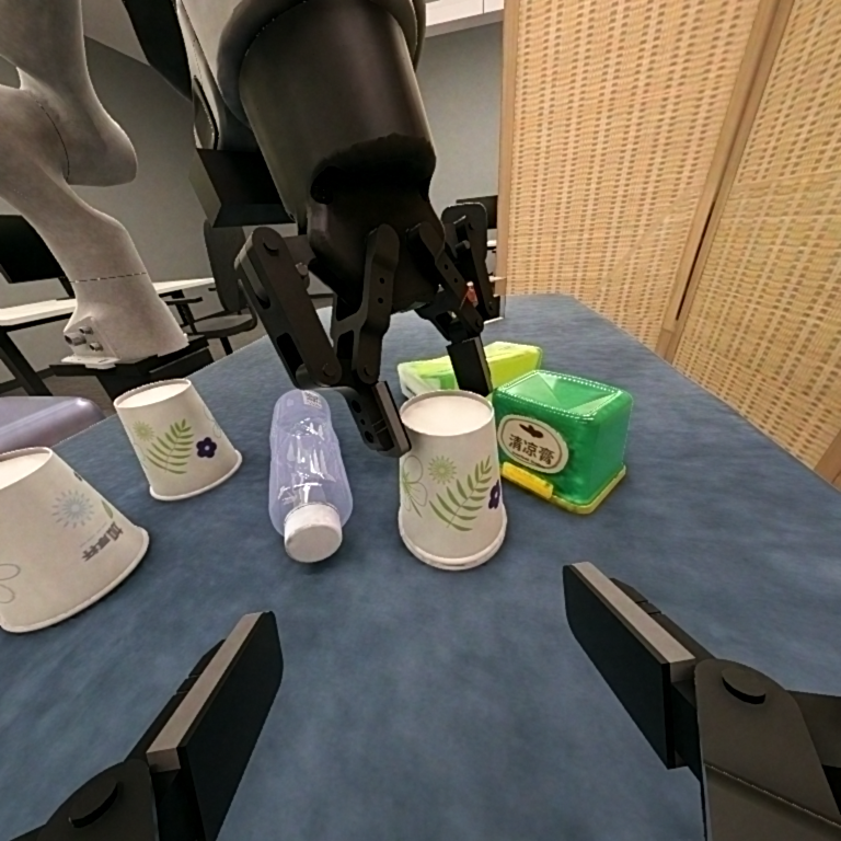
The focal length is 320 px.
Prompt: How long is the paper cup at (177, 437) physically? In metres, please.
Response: About 0.106 m.

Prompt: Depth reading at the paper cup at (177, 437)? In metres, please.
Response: It's about 0.258 m away.

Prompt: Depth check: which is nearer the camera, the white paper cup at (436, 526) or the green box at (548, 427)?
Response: Going with the white paper cup.

